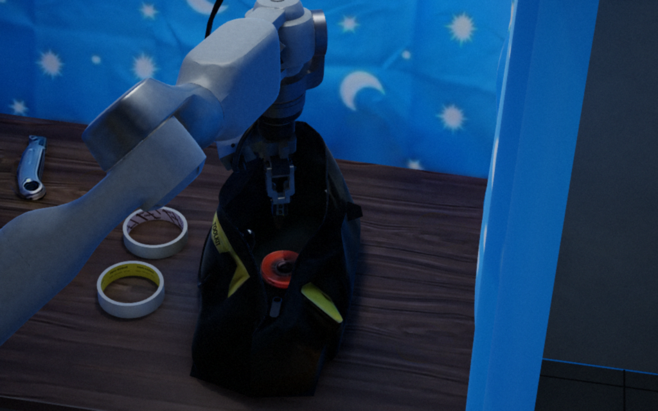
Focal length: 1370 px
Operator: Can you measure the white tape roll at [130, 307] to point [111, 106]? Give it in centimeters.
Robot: 60 cm.
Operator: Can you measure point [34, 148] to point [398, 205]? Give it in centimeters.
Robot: 59 cm.
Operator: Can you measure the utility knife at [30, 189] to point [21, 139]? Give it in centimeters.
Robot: 15 cm.
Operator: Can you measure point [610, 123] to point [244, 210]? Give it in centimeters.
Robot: 79 cm.
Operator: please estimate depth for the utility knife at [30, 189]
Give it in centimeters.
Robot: 212 cm.
